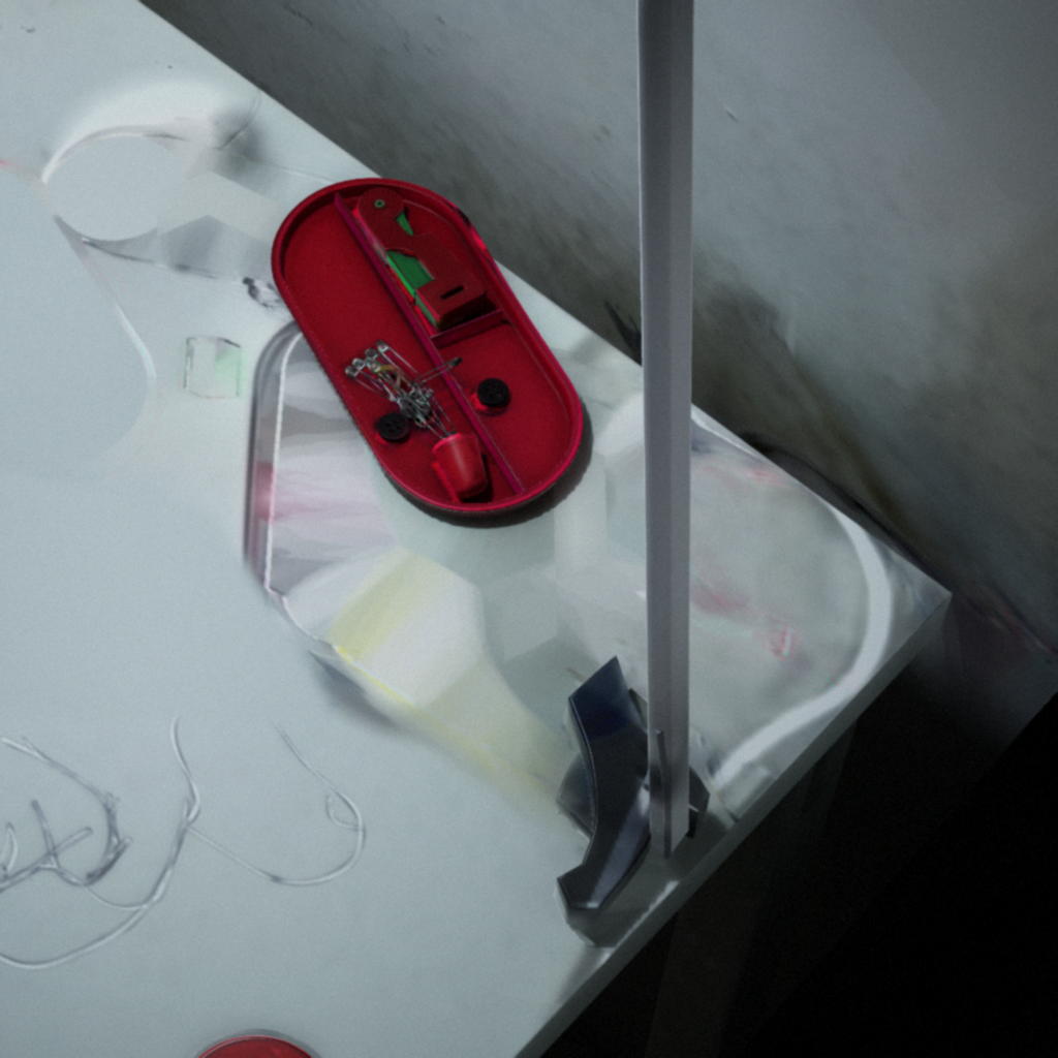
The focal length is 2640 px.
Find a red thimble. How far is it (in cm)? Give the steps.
Position in the image: (463, 481)
Edges: (449, 436), (478, 492)
Size in the image = √((478 − 449)² + (492 − 436)²) = 63 px
True size ≈ 2.1 cm
Depth = focal length × true size ÷ size in the image = 2640 × 2.1 ÷ 63 = 88.0 cm
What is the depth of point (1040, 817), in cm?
90.7
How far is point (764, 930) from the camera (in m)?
1.06
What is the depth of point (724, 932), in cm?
106.6
